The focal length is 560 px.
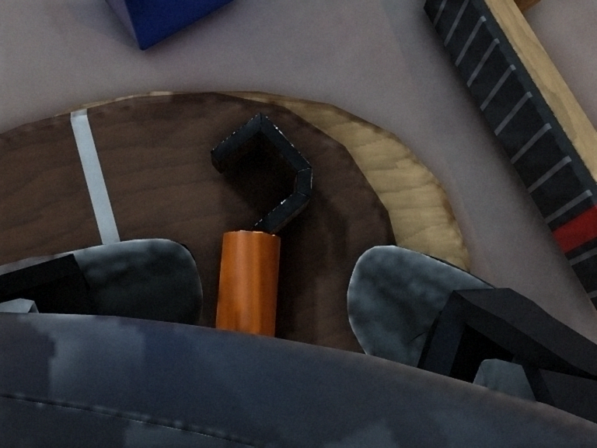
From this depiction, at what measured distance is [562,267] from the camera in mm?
152

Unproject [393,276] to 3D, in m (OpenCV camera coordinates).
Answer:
(0.017, 0.009, 0.101)

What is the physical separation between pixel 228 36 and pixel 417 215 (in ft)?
0.235

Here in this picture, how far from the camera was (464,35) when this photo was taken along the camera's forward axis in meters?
0.150

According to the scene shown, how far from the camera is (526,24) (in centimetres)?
14.0

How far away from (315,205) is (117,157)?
0.050 metres

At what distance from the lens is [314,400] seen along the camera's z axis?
2.3 centimetres

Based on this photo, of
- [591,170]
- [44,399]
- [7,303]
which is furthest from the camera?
[591,170]

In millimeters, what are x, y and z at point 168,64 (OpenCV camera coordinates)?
(-35, -43, 153)

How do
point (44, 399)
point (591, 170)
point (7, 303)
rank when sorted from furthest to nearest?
point (591, 170)
point (7, 303)
point (44, 399)

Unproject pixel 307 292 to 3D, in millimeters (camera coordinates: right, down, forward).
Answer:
(2, 16, 136)

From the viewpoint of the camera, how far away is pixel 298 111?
5.90 inches

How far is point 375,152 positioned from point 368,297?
56mm

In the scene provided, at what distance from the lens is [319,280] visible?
0.449 feet

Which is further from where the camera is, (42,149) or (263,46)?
(263,46)

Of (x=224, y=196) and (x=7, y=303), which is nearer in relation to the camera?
(x=7, y=303)

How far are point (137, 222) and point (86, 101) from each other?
0.127 ft

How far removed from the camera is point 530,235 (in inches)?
6.01

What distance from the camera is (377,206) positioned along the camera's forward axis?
14.3 cm

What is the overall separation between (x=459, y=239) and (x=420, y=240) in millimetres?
11

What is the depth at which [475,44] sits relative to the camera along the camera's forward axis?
14.7 cm

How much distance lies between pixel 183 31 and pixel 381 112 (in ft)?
0.194

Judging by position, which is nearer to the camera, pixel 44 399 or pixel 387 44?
pixel 44 399
